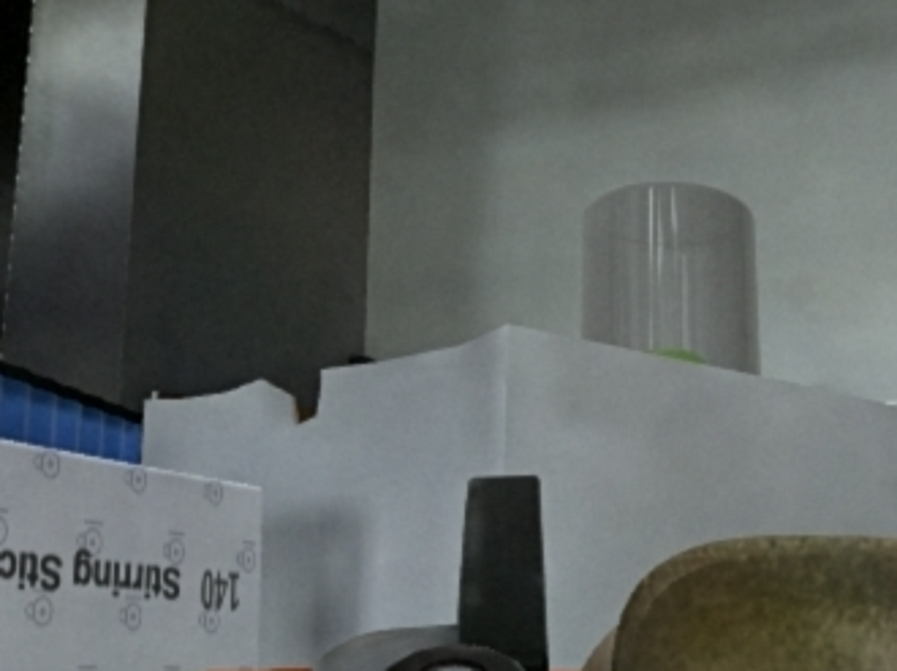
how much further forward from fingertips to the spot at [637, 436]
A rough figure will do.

37 centimeters

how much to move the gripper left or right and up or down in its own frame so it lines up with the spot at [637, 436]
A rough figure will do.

2 centimeters to the right / 14 centimeters down

